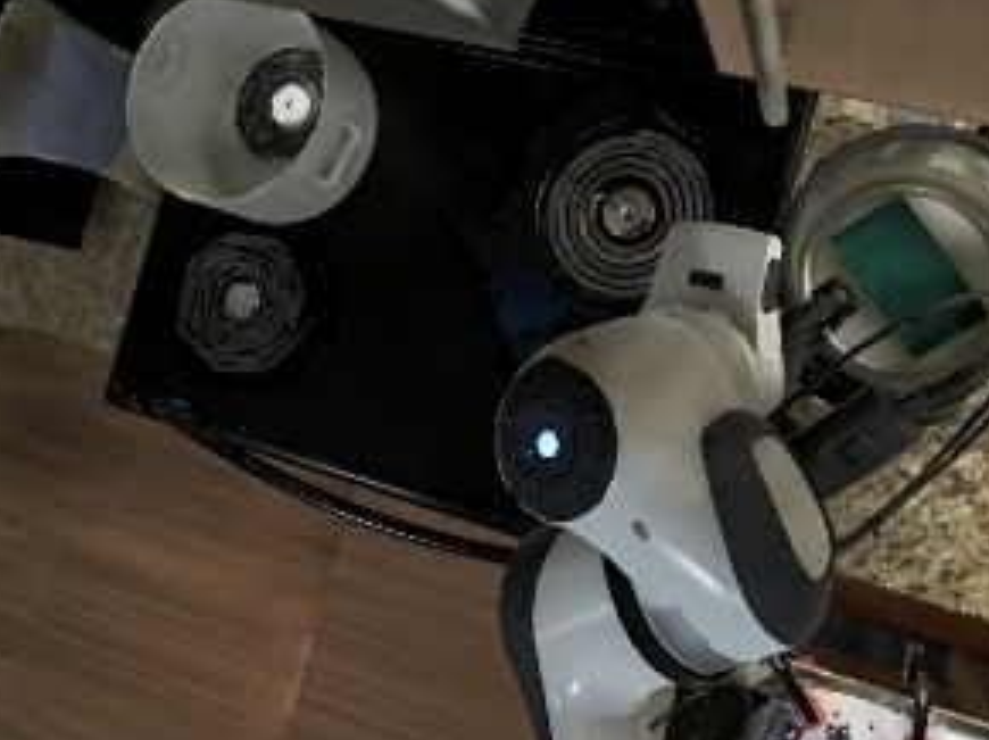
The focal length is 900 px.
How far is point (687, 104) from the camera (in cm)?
100.7
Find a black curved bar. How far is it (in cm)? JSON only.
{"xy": [312, 492], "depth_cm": 113.8}
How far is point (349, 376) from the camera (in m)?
1.065
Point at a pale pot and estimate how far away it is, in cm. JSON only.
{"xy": [199, 86], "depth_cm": 109.0}
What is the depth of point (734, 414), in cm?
42.8
